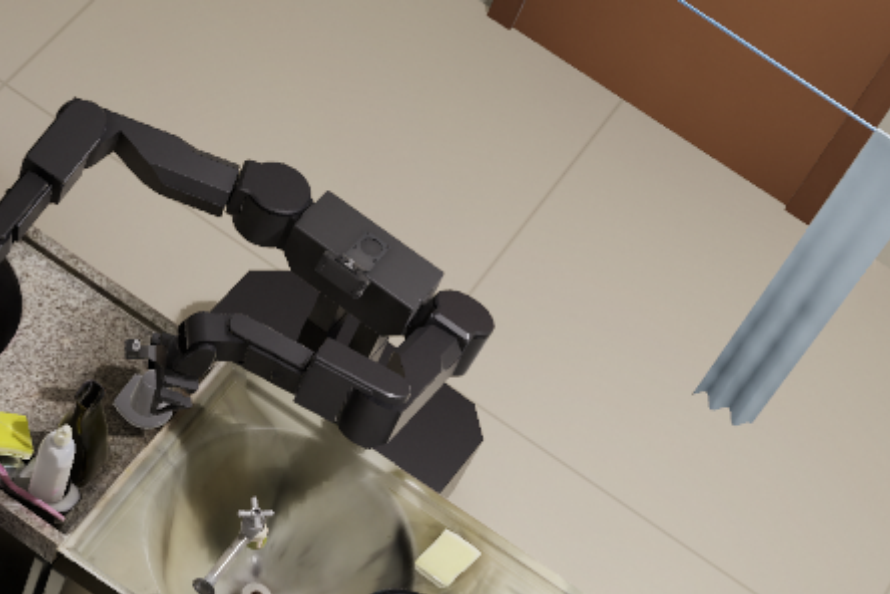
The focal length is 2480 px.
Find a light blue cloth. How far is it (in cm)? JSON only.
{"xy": [814, 293], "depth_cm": 320.5}
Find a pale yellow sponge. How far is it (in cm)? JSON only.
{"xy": [448, 556], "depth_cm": 422.9}
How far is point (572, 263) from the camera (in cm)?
575.3
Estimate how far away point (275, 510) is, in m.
4.379
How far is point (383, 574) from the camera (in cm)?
429.4
